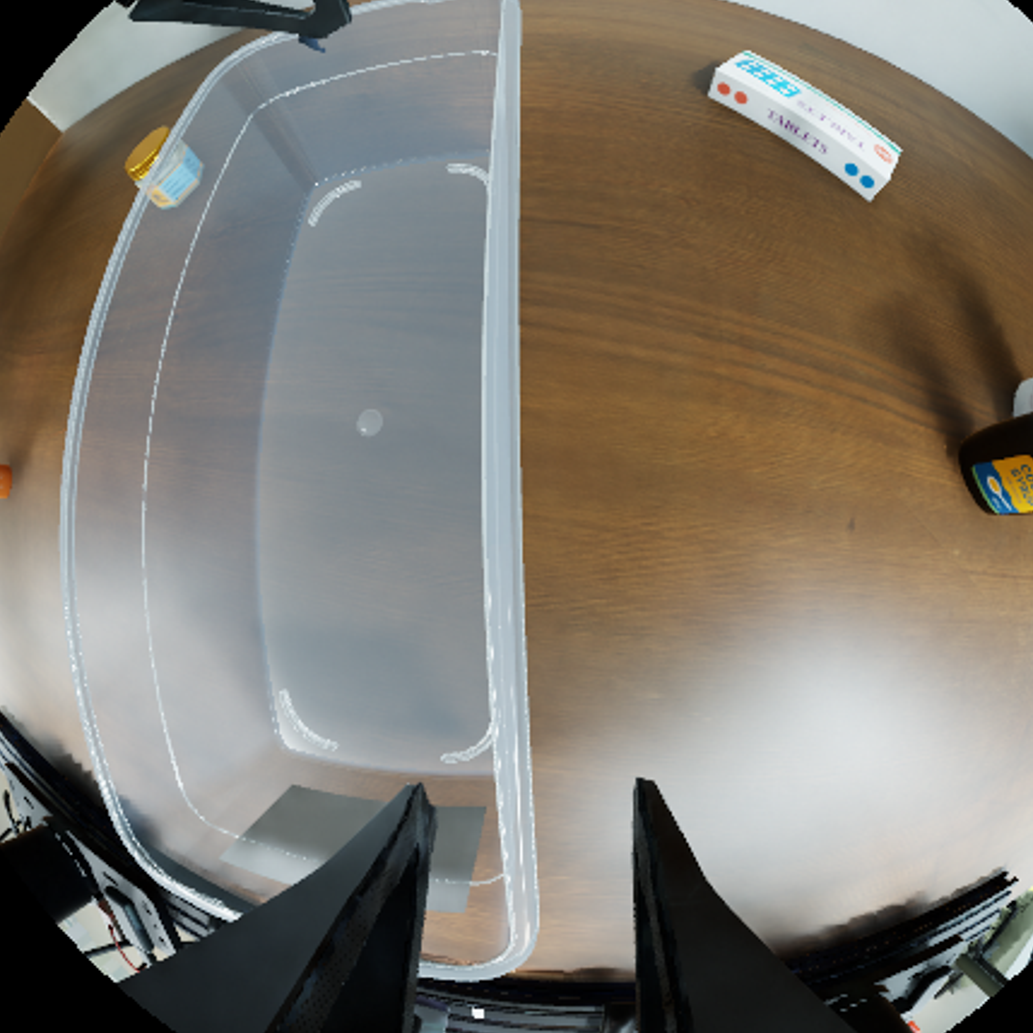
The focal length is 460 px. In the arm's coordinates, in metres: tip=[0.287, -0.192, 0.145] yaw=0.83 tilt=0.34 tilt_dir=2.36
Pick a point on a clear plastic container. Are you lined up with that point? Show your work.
Clear plastic container: at (220, 622)
Where the gripper would land: (540, 688)
Gap right in the picture: about -0.126 m
Gap up in the picture: about 0.023 m
Picture right, in the arm's axes = (cos(yaw), sin(yaw)) = (cos(0.83), sin(0.83)) = (0.675, 0.738)
Picture up, in the arm's axes = (-sin(yaw), cos(yaw)) = (-0.738, 0.675)
Move = gap right * picture right + gap up * picture up = -0.126 * (0.675, 0.738) + 0.023 * (-0.738, 0.675) = (-0.102, -0.077) m
New position = tip + move = (0.287, -0.192) + (-0.102, -0.077) = (0.185, -0.269) m
Length of the move = sqrt((-0.102)^2 + (-0.077)^2) = 0.128 m
Lined up (within 0.02 m)? 0.128 >= 0.02, so no
